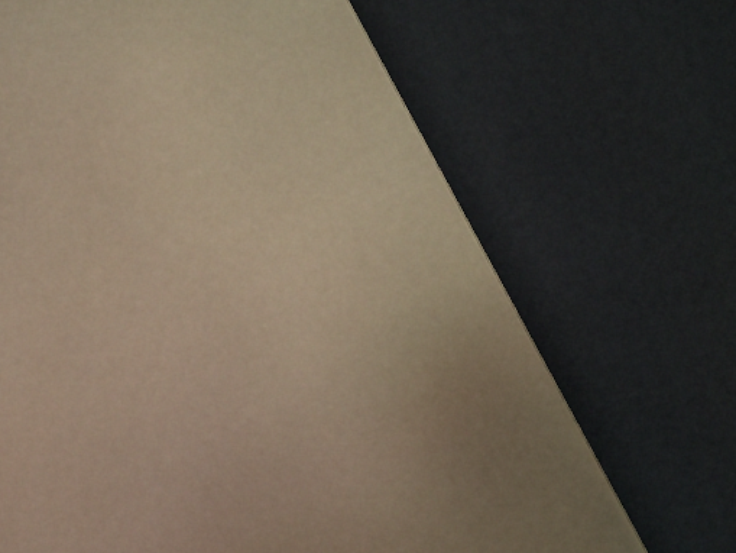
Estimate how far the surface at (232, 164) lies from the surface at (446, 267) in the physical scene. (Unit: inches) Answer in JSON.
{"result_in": 0.9}
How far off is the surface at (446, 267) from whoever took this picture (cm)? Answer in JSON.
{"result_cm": 12.8}
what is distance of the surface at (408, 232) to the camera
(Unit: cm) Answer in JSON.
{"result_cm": 12.8}
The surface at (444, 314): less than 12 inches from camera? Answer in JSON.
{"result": true}
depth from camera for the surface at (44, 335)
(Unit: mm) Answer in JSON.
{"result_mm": 122}
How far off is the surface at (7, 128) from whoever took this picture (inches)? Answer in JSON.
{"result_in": 4.9}
